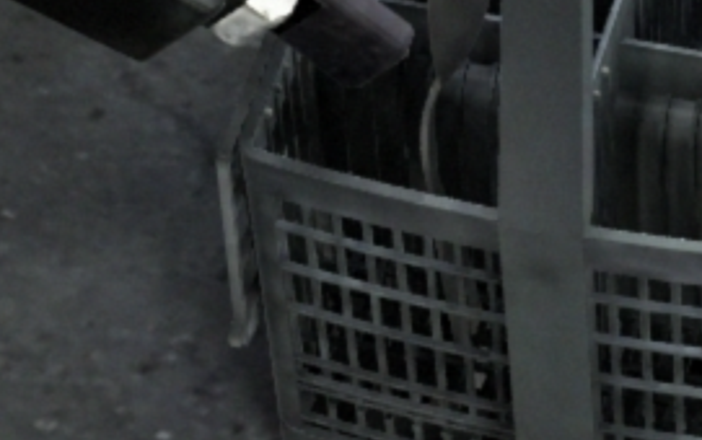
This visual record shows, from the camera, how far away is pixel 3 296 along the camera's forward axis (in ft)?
4.67

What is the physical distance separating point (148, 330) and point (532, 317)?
14.7cm

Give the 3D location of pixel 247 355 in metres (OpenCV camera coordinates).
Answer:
(-0.025, 0.032, 1.409)

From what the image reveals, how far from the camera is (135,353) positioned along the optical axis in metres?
1.41

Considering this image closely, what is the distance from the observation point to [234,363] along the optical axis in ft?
4.62

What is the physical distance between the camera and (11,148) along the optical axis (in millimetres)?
1455

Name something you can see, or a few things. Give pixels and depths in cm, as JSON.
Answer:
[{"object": "silver spoon", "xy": [459, 24], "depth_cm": 126.7}]

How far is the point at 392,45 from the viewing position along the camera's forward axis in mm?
1245

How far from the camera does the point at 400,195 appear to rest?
1282 mm

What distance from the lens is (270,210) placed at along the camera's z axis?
4.289 ft

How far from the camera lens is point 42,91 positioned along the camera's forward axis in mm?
1467

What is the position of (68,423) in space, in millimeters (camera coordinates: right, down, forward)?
(-67, 48, 1398)
